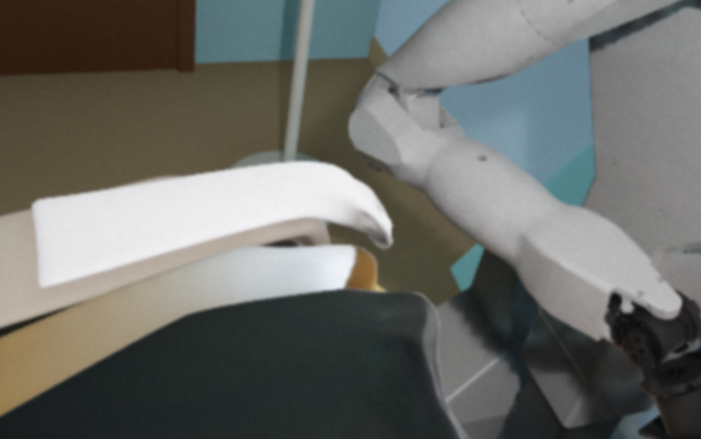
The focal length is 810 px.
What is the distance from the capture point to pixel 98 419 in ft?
1.768

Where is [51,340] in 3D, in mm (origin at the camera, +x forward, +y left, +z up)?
(625, 237, -96)

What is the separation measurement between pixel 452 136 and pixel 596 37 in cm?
24.4

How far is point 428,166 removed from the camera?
3.313ft

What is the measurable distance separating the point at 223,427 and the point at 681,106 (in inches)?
27.07

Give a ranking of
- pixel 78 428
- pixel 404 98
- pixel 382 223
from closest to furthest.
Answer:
pixel 78 428
pixel 382 223
pixel 404 98

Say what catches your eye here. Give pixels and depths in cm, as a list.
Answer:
- white garment (164, 210): 68.9 cm

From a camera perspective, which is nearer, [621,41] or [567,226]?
[567,226]

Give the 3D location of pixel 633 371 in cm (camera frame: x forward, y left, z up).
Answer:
(121.2, -41.8, -22.6)

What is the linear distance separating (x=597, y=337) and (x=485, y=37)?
34.9 cm

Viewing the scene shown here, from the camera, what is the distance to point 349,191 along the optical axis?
2.352ft

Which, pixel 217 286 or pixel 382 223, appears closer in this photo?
pixel 217 286

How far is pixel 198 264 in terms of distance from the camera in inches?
25.90

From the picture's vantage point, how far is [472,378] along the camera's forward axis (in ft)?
4.858

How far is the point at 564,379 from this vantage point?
125.7 cm

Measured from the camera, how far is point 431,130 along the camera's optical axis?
101.9 cm

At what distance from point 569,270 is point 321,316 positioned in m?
0.363

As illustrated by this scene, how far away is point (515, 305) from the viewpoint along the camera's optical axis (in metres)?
1.453
